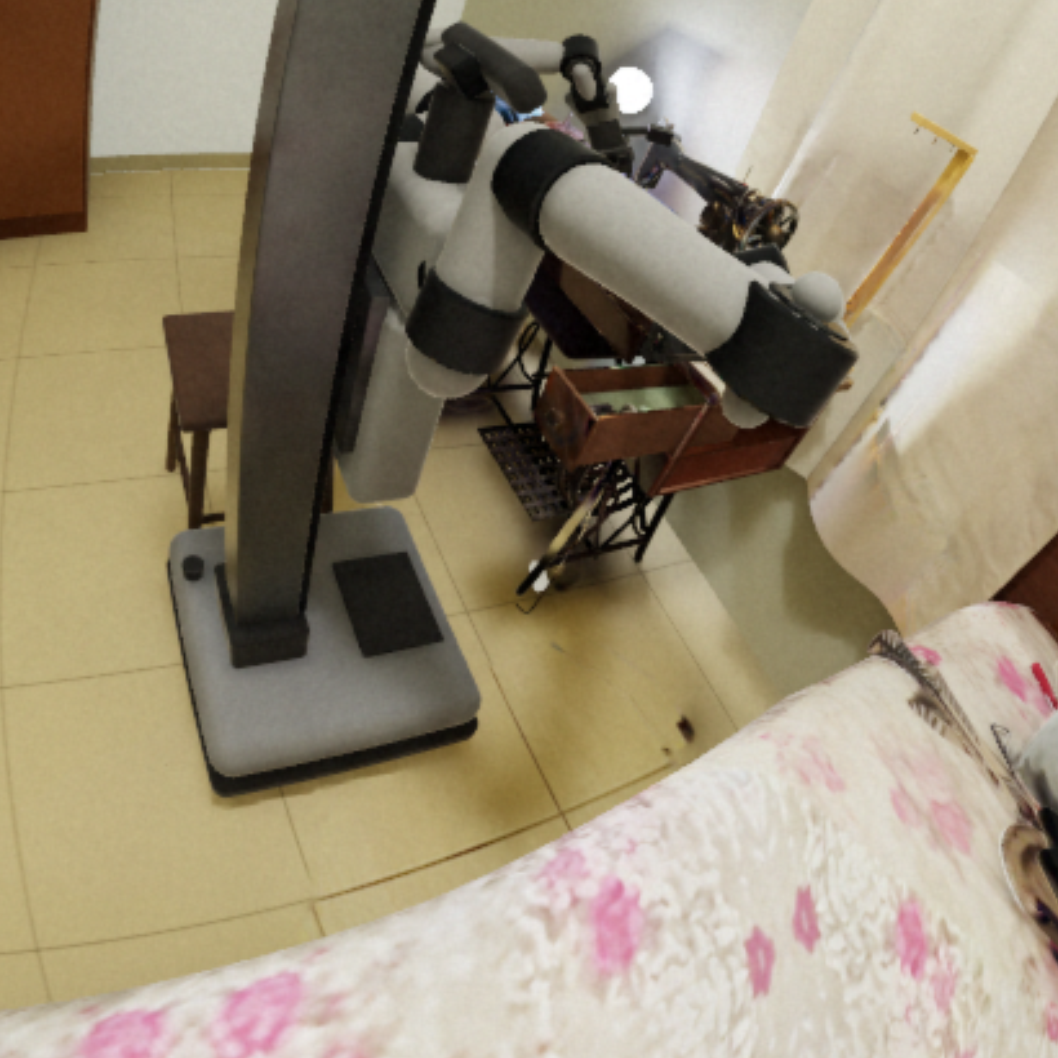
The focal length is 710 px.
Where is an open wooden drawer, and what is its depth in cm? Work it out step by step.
Location: (620, 439)
Opposite edges: (531, 420), (699, 414)
Span in pixels = sqrt((699 - 531)**2 + (420 - 414)**2) = 168 px
Physical span ~ 25.2 cm
Distance = focal length * physical span / span in pixels = 710 * 25.2 / 168 = 106.5 cm
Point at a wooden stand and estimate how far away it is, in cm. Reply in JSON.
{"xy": [930, 210], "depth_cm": 96.8}
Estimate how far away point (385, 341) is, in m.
0.703
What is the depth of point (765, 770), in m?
0.625
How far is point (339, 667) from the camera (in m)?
1.107
